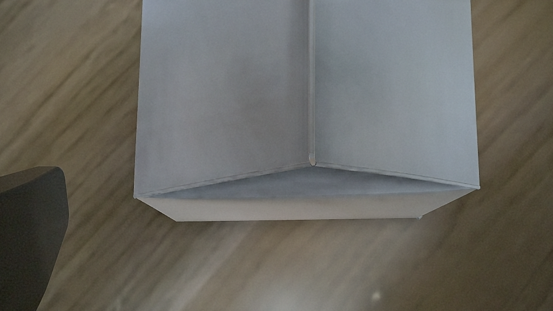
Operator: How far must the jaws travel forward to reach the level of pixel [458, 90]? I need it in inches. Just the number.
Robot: 1.3
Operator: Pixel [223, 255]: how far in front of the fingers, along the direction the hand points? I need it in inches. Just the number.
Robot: 3.3
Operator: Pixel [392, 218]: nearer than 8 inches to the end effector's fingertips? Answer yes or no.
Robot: yes
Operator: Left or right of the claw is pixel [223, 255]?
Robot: left
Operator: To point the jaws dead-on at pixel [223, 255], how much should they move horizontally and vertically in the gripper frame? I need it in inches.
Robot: left by 1.0, then down by 2.3
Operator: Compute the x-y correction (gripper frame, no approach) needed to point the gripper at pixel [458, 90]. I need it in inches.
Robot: right by 1.2, then up by 0.4
